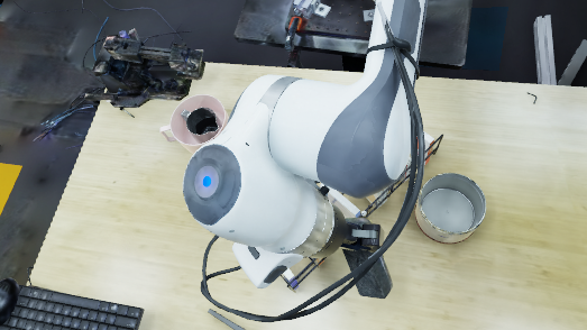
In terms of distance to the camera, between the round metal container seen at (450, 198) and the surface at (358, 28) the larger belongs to the surface at (358, 28).
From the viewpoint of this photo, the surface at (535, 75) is 180.1 cm away.
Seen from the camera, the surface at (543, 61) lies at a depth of 176.6 cm.
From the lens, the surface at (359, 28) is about 113.6 cm away.
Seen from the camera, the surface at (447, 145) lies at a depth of 93.9 cm.
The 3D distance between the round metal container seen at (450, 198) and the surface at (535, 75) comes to 122.1 cm.
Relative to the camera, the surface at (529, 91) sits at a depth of 96.0 cm.
